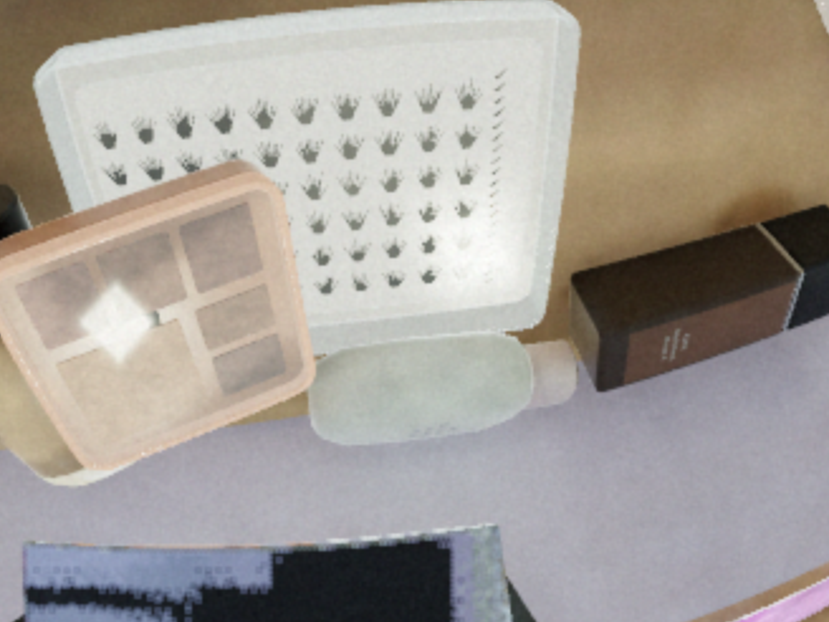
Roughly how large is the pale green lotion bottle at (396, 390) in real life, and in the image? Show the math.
Actual span ≈ 6.7 cm
Edges: (308, 400), (533, 375)
Span in the image = √((533 - 308)² + (400 - 375)²) = 226 px
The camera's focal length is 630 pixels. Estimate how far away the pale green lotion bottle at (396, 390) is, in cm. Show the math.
Distance from the camera = focal length · actual span / span in the image = 630 · 6.7 / 226 = 18.7 cm
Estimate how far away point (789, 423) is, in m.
0.19
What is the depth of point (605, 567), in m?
0.17
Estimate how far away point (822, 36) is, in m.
0.17
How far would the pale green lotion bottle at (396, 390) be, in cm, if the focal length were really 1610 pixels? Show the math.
Distance from the camera = focal length · actual span / span in the image = 1610 · 6.7 / 226 = 47.7 cm
